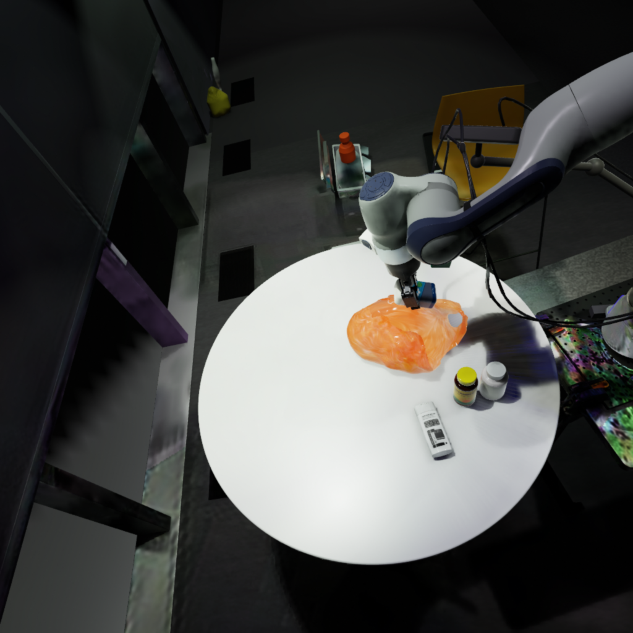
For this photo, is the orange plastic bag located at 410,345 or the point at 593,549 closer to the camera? the orange plastic bag located at 410,345
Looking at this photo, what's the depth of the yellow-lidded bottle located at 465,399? 98.1 cm
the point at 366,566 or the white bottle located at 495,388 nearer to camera the white bottle located at 495,388
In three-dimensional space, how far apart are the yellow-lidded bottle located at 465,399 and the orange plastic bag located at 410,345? 16.9 cm
